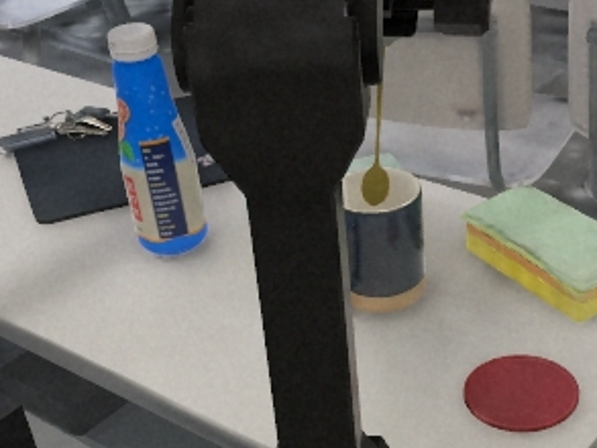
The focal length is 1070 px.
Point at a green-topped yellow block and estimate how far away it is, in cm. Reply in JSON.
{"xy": [545, 247], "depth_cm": 92.2}
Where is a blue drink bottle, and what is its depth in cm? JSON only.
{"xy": [176, 210], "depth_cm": 99.9}
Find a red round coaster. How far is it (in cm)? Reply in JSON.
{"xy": [508, 408], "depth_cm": 82.4}
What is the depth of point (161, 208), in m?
0.994
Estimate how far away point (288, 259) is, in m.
0.474
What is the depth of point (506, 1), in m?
1.591
